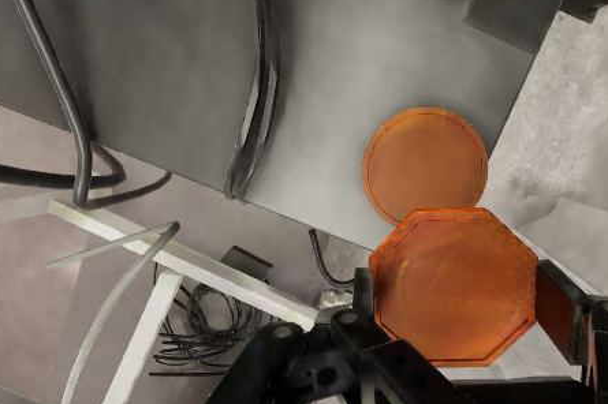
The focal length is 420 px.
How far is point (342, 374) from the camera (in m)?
0.118
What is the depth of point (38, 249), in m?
1.128
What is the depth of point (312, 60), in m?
0.216
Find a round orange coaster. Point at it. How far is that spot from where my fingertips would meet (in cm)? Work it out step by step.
Where the fingertips would meet: at (448, 282), depth ≈ 17.1 cm
Round orange coaster: at (413, 171), depth ≈ 22.3 cm
Forward = object depth - fingertip depth = 22.3 - 17.1 = 5.2 cm
Right of the fingertips ≈ -0.8 cm
Down from the fingertips ≈ -5.2 cm
Straight-line distance = √(forward² + right² + down²) = √(5.2² + (-0.8)² + (-5.2)²) = 7.4 cm
